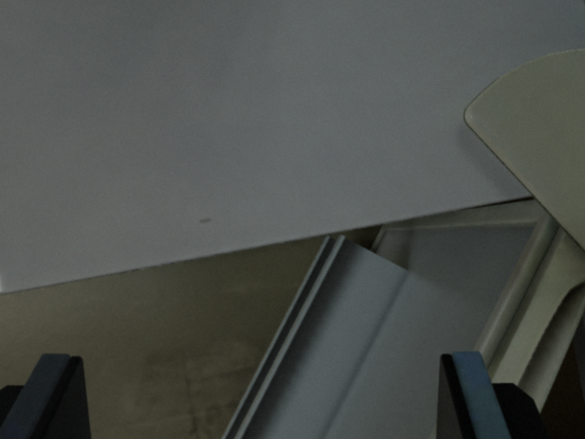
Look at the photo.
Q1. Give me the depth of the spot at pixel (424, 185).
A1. Its depth is about 37.5cm.

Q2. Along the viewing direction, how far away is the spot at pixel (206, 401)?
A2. It's 120.6cm away.

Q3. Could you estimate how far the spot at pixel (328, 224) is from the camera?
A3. 37.5cm from the camera.

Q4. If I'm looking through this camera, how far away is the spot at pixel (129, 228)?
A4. The depth is 37.5cm.

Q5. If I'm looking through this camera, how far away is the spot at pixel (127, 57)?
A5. I'd say 37.7cm.

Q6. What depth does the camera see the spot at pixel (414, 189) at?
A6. Depth: 37.5cm.

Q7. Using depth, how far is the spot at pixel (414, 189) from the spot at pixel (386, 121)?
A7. ~3.7cm

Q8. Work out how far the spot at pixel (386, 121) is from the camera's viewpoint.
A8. The camera is 37.6cm from the spot at pixel (386, 121).

